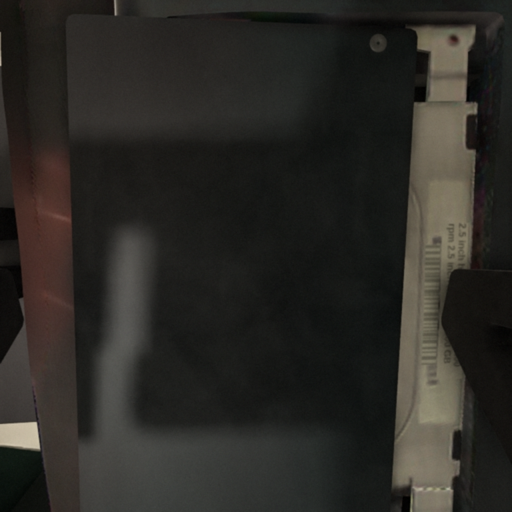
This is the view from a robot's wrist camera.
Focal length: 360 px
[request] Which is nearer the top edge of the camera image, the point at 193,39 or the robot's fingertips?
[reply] The point at 193,39.
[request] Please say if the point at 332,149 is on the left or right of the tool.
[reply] right
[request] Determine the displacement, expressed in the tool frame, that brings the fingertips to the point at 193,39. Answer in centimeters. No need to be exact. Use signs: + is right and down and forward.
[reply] -1, -5, 2
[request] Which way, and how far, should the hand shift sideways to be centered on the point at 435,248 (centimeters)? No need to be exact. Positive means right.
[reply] 5
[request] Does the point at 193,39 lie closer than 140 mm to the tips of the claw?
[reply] Yes.
